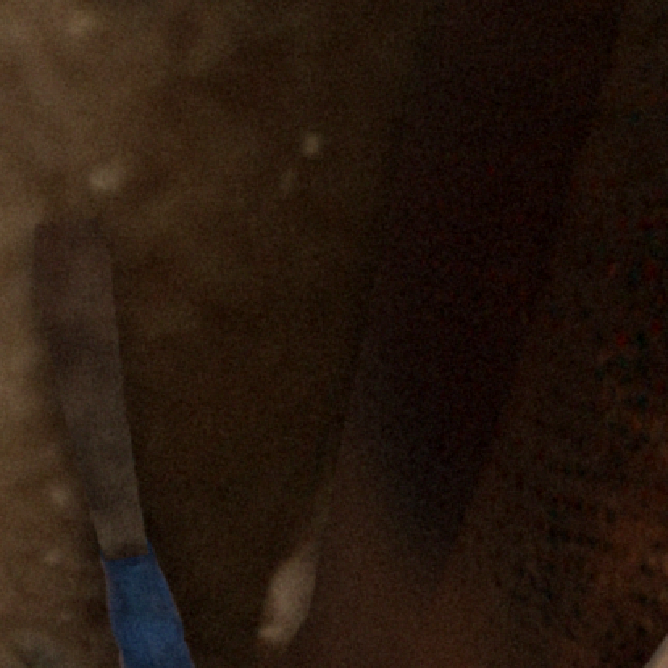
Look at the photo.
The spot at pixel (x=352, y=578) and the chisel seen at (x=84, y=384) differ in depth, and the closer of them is the chisel seen at (x=84, y=384).
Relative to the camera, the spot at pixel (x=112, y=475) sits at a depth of 0.162 meters.
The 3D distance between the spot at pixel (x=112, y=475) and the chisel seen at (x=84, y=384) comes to 0.028 meters.
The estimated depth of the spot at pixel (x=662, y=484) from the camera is 0.087 meters.
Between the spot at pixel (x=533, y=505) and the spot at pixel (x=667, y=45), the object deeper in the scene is the spot at pixel (x=533, y=505).
